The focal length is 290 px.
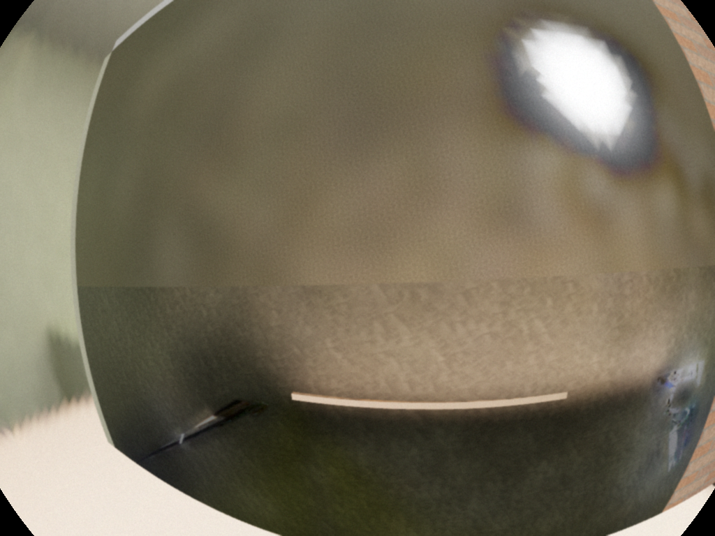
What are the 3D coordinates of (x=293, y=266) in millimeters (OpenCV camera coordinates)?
(-152, -4, 679)

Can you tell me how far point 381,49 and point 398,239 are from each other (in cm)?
50.5

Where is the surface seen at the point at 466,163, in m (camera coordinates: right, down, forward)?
(0.236, -0.225, 0.567)

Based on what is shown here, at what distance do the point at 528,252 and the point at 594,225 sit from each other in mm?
186

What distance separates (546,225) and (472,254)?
7.21 inches

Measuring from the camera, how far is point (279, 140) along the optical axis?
2.227 ft

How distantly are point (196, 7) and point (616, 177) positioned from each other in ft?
5.554

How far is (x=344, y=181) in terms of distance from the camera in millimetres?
639

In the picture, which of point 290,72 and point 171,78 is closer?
point 290,72

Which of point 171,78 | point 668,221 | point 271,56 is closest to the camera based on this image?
point 668,221

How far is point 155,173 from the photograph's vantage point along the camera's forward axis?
816 millimetres

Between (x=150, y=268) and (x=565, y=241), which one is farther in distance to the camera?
(x=150, y=268)

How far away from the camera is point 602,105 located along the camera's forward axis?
0.459 m

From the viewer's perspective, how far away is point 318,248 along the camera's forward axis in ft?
2.167

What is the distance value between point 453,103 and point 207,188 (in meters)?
0.696

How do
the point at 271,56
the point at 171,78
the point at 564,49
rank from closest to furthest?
1. the point at 564,49
2. the point at 271,56
3. the point at 171,78

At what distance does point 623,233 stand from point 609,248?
0.194 feet

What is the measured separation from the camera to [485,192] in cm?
56.0

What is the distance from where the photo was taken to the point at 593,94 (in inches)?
18.23

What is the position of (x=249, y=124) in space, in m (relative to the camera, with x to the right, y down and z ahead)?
(-0.301, -0.401, 0.703)

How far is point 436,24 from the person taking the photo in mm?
557

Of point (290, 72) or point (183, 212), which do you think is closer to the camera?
point (290, 72)

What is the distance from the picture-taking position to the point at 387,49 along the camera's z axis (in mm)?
595
